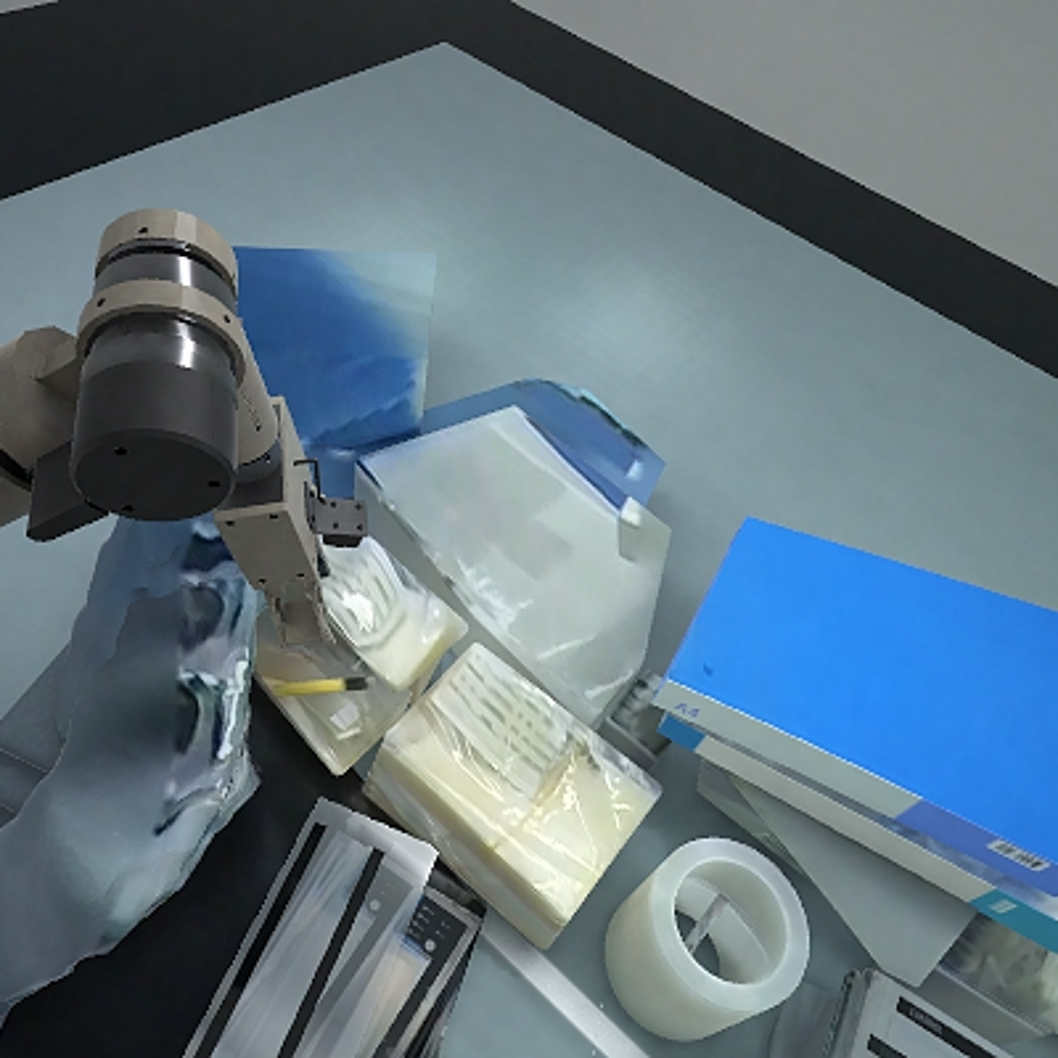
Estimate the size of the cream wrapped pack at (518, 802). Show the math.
Real size: about 18.7 cm
Opposite edges: (404, 712), (604, 869)
Apparent size = sqrt((604 - 404)^2 + (869 - 712)^2) = 254 px
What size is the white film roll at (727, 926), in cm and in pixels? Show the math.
Real size: about 15.8 cm
Opposite edges: (634, 1019), (781, 873)
Apparent size = sqrt((781 - 634)^2 + (1019 - 873)^2) = 207 px
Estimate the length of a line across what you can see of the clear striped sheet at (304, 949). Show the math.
Real size: about 10.8 cm
Opposite edges: (251, 923), (383, 989)
Apparent size = sqrt((383 - 251)^2 + (989 - 923)^2) = 148 px
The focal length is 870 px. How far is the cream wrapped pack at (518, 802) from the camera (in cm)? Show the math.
Distance = focal length * real size / apparent size = 870 * 18.7 / 254 = 64.1 cm
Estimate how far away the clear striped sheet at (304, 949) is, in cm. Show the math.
Distance = focal length * real size / apparent size = 870 * 10.8 / 148 = 63.5 cm
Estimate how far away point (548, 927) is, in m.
0.624
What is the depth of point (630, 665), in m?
0.754
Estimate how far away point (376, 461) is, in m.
0.845
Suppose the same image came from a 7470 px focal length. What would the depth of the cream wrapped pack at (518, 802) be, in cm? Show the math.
Distance = focal length * real size / apparent size = 7470 * 18.7 / 254 = 550.0 cm
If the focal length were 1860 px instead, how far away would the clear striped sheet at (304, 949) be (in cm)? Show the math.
Distance = focal length * real size / apparent size = 1860 * 10.8 / 148 = 135.7 cm
